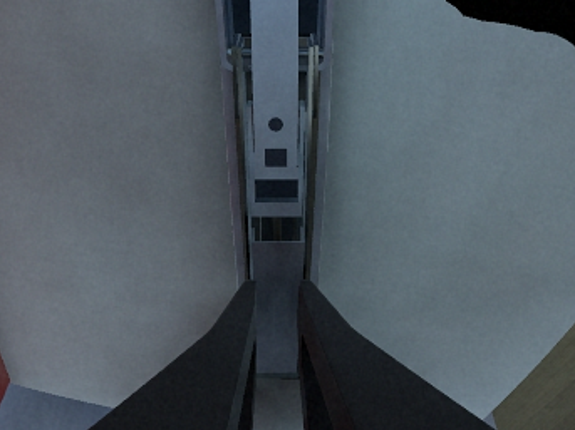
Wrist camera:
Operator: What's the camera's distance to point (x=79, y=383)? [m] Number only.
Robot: 0.21
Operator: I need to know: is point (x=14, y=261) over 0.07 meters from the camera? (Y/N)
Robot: Y
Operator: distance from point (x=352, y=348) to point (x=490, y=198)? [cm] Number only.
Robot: 9
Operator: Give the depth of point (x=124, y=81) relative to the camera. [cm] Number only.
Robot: 12
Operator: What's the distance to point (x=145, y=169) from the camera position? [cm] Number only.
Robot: 14
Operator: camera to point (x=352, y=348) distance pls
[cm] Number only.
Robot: 8
